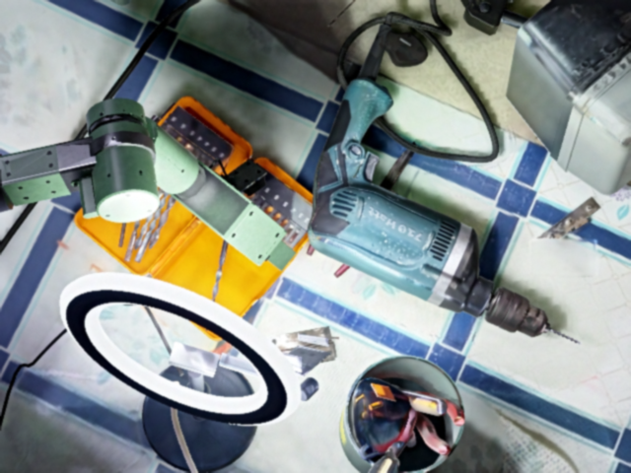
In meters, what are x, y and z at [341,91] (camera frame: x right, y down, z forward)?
(0.030, -0.166, 1.791)

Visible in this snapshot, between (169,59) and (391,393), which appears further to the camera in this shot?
(169,59)

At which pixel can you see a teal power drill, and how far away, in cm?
(381, 239), 167.7 cm

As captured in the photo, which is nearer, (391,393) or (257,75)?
(391,393)

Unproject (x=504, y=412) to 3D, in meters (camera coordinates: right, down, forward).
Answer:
(0.206, 0.192, 1.713)

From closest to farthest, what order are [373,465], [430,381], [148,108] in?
[373,465]
[430,381]
[148,108]

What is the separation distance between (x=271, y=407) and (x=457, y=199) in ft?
1.710

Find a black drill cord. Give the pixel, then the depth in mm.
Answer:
(395,136), 1765 mm

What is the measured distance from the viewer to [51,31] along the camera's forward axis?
179.5 centimetres

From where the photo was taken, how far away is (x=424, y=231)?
66.28 inches

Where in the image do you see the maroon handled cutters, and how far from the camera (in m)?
(398,169), 1.761 m

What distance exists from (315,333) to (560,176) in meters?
0.332

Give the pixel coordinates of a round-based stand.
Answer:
(215, 444)

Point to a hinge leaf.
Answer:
(575, 216)

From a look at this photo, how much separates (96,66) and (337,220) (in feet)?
1.122

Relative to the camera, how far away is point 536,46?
5.320 ft

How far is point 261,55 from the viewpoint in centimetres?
179.7

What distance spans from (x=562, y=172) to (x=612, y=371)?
0.232m

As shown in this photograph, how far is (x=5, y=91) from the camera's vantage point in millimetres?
1777

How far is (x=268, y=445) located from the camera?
1695 millimetres

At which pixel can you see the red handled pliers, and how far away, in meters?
(435, 440), 1.563 meters

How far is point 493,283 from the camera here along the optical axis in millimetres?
1698

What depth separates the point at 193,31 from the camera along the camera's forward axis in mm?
1801
